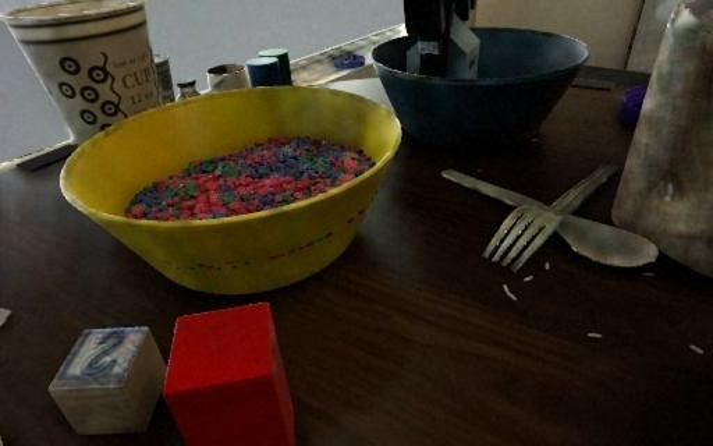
Of the pair the wooden number cube at [113, 390] and pixel [348, 290], the one farther out is pixel [348, 290].
The nearer to the camera, of the dark blue bowl at [474, 117] and the yellow bowl at [100, 170], is the yellow bowl.
A string stretched from the dark blue bowl at [474, 117] to the spoon at [621, 243] would measure 13.6 cm.
Pixel [541, 209] sits deeper in the scene than the red block at [255, 409], by 13.9 cm.
In camera coordinates, the spoon at [621, 243] has a depth of 24.7 cm.
